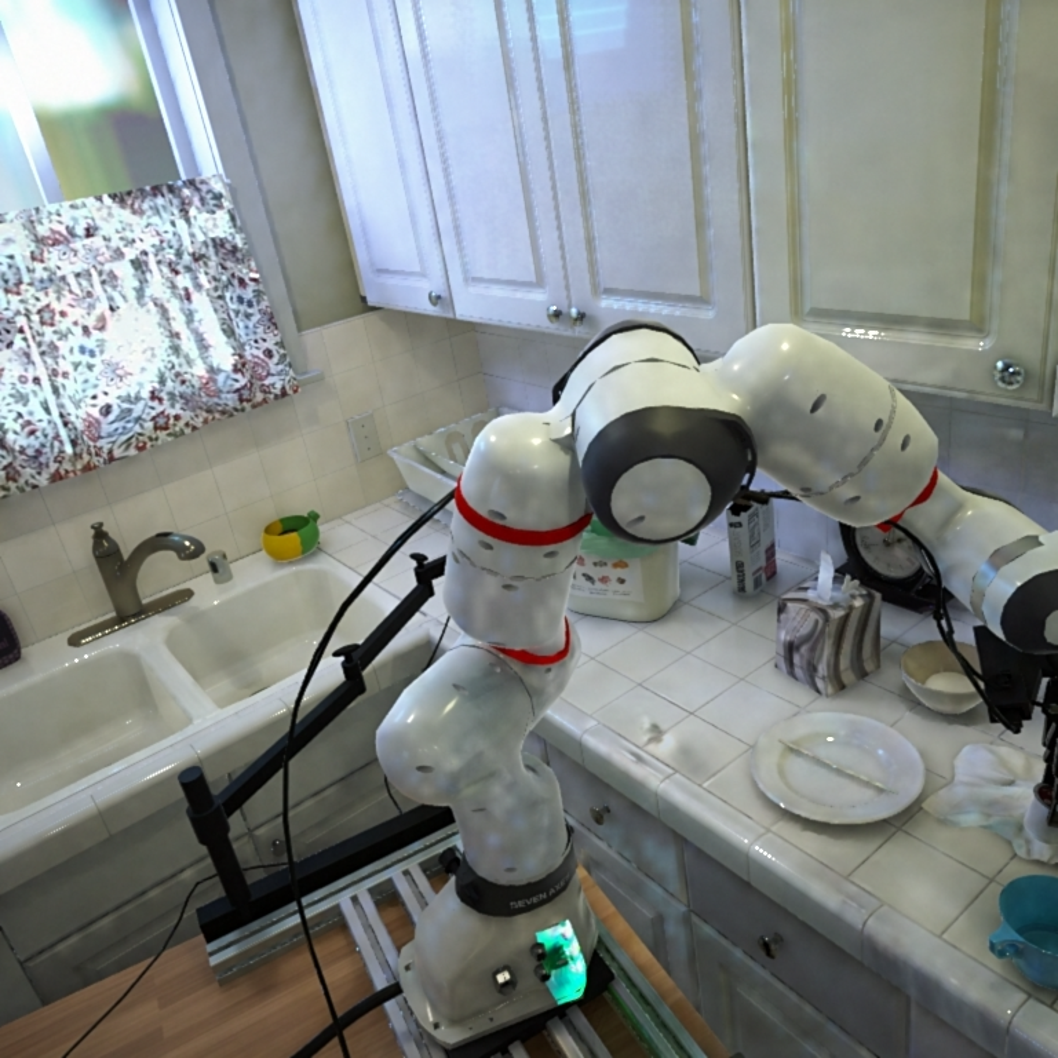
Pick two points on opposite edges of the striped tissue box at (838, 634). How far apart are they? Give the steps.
Actual size ≈ 14.6 cm
Edge pixels: (777, 633), (879, 636)
Size in pixels = √((879 - 777)² + (636 - 633)²) = 102 px
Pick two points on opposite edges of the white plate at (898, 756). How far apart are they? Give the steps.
Actual size ≈ 21.0 cm
Edge pixels: (751, 768), (924, 768)
Size in pixels = 924 - 751 = 173 px
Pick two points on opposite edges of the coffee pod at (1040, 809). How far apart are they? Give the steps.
Actual size ≈ 5.9 cm
Edge pixels: (1040, 782), (1040, 841)
Size in pixels = 841 - 782 = 59 px
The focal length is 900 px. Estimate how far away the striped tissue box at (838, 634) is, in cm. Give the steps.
Distance from the camera = focal length × actual size / size in pixels = 900 × 14.6 / 102 = 128.8 cm
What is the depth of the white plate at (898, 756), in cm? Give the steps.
Distance from the camera = focal length × actual size / size in pixels = 900 × 21.0 / 173 = 109.2 cm
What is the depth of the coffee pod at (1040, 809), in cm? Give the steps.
Distance from the camera = focal length × actual size / size in pixels = 900 × 5.9 / 59 = 90.0 cm
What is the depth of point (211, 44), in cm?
177.6
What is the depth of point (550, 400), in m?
2.177
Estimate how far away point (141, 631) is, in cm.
185.1
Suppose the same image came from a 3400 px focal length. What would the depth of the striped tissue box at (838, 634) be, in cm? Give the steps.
Distance from the camera = focal length × actual size / size in pixels = 3400 × 14.6 / 102 = 486.7 cm
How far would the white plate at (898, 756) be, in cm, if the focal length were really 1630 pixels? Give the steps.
Distance from the camera = focal length × actual size / size in pixels = 1630 × 21.0 / 173 = 197.9 cm
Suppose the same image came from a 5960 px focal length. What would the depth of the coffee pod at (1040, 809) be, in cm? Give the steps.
Distance from the camera = focal length × actual size / size in pixels = 5960 × 5.9 / 59 = 596.0 cm
